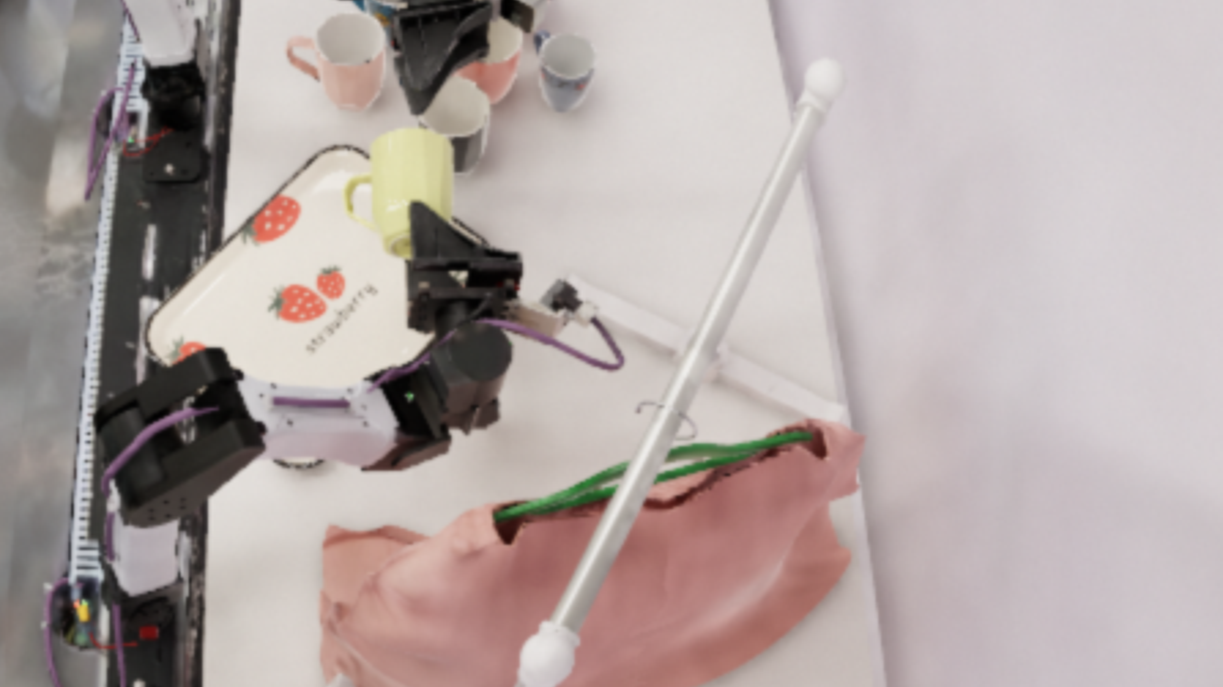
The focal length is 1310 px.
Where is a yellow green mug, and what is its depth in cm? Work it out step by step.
Pixel: (392, 157)
Endpoints: (366, 228), (451, 143)
Apparent size = √((451 - 366)² + (228 - 143)²) = 120 px
True size ≈ 11.8 cm
Depth = focal length · true size / apparent size = 1310 · 11.8 / 120 = 128.8 cm
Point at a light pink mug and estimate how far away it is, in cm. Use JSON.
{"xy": [351, 42], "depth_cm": 156.5}
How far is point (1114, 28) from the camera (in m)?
0.859
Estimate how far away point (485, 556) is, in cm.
94.0
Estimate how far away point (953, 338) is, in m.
1.185
